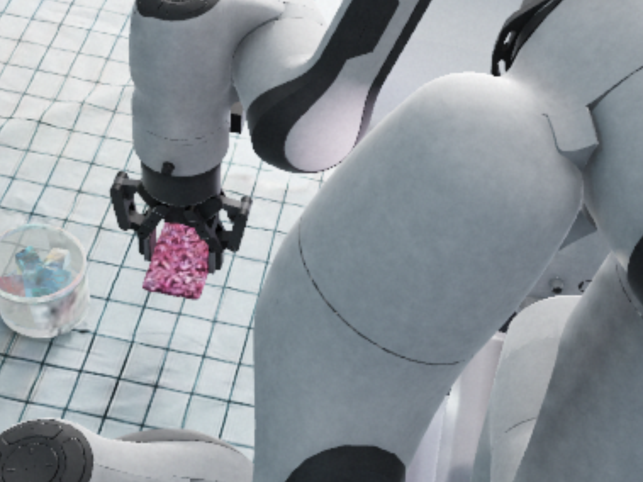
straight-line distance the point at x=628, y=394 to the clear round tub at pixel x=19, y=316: 72.4 centimetres
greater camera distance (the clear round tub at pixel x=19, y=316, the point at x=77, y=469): The clear round tub at pixel x=19, y=316
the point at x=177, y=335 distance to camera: 125.1 centimetres
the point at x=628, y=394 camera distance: 65.7 centimetres
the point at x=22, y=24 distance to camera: 155.9 centimetres
